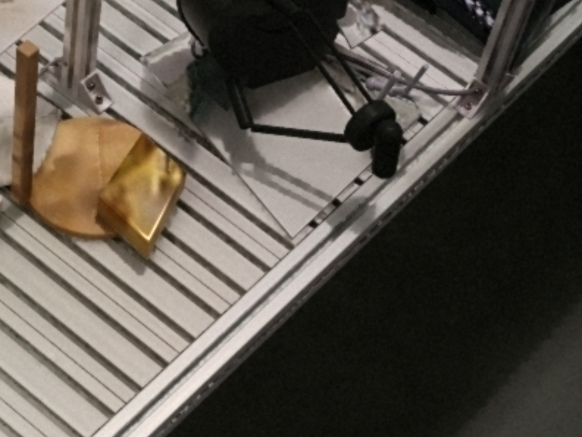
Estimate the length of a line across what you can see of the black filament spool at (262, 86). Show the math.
True span ≈ 26.6 cm
Endpoints: (204, 136), (364, 1)
Span in the image = √((364 - 204)² + (136 - 1)²) = 209 px
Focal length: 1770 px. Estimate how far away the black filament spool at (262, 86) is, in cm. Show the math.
Depth = focal length × true span / span in the image = 1770 × 26.6 / 209 = 225.3 cm
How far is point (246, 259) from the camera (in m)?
2.052
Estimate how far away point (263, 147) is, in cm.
214.4
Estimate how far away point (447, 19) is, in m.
2.321
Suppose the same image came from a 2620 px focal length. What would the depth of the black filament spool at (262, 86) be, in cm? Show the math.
Depth = focal length × true span / span in the image = 2620 × 26.6 / 209 = 333.5 cm
